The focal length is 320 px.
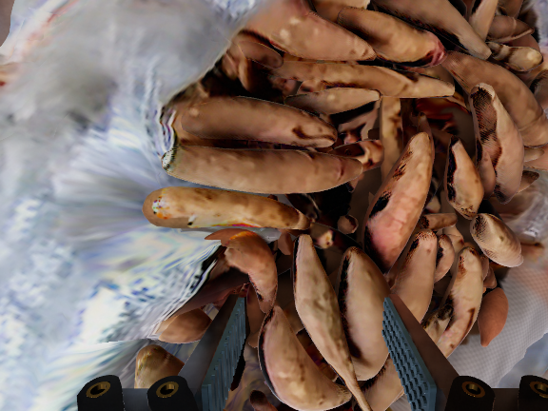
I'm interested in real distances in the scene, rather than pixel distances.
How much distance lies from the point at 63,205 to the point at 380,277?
0.172m

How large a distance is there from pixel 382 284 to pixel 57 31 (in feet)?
0.869

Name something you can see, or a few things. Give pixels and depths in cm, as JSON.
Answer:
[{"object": "sweet potato", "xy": [321, 308], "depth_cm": 18.2}]

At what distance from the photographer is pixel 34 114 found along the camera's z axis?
0.620 feet

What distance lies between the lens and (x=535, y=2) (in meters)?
0.249

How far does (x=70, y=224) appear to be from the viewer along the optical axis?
6.09 inches

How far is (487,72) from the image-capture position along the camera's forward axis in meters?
0.199

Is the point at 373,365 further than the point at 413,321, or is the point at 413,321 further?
the point at 373,365

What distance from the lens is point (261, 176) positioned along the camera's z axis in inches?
6.64

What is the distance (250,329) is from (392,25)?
0.217 meters

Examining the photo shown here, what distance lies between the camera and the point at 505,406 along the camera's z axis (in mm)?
86

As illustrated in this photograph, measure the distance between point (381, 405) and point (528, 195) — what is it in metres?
0.239

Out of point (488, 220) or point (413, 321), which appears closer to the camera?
point (413, 321)

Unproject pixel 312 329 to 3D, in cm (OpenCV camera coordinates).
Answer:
(2.3, 7.3, 18.6)

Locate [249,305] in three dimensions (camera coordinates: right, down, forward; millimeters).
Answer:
(-16, 70, 225)

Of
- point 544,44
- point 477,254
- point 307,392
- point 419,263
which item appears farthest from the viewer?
point 544,44

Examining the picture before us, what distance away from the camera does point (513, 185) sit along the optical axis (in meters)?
0.250

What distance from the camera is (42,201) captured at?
0.156 meters
